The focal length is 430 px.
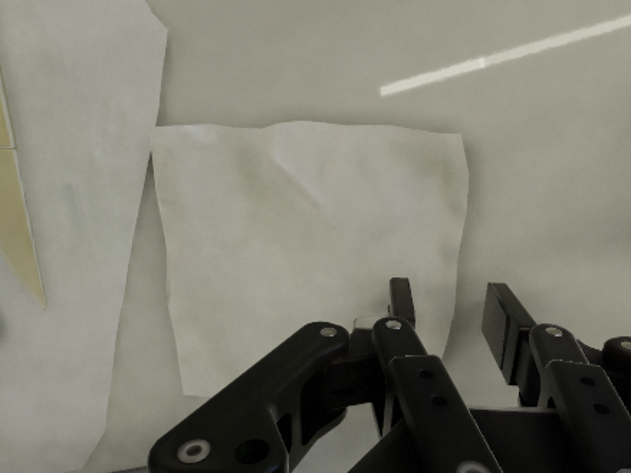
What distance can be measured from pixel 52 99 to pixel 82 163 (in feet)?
0.08

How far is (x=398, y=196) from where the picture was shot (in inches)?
6.65

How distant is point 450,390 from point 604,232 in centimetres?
12.7

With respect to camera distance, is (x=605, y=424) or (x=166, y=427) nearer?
(x=605, y=424)

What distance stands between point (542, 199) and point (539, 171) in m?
0.01

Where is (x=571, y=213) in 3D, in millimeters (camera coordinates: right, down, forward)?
(105, -10, 164)

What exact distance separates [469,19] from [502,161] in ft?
0.17

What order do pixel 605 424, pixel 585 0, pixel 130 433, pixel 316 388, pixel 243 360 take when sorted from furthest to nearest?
1. pixel 130 433
2. pixel 243 360
3. pixel 585 0
4. pixel 316 388
5. pixel 605 424

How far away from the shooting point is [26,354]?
0.21 meters

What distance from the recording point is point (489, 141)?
0.16 metres

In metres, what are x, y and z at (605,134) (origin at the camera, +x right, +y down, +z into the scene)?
(0.113, -0.040, 0.154)

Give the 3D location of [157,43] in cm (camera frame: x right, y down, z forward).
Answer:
(-5.6, -7.0, 16.6)

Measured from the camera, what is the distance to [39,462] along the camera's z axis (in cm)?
23.0

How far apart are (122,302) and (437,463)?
0.557ft

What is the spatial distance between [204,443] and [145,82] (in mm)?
139

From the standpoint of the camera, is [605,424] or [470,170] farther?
[470,170]

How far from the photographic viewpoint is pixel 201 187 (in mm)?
179

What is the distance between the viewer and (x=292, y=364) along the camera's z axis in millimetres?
101

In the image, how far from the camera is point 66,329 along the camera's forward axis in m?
0.21

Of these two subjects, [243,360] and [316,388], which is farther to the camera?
[243,360]

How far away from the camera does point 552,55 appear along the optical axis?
15.0 cm

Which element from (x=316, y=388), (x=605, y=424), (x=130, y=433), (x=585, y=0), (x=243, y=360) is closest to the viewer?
(x=605, y=424)

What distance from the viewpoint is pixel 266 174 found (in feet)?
0.56
